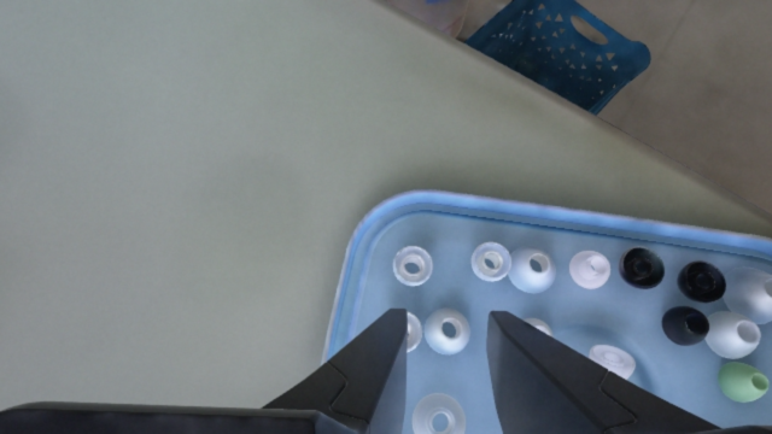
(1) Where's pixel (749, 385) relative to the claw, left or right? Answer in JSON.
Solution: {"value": "right"}
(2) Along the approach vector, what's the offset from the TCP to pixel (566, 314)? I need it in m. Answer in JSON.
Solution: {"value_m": 0.043}
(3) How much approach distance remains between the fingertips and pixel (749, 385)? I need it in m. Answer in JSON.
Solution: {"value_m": 0.026}
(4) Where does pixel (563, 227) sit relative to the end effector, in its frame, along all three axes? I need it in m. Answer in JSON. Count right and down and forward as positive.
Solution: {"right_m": 0.047, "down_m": -0.006, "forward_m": 0.065}
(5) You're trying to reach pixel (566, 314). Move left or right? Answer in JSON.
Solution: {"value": "right"}
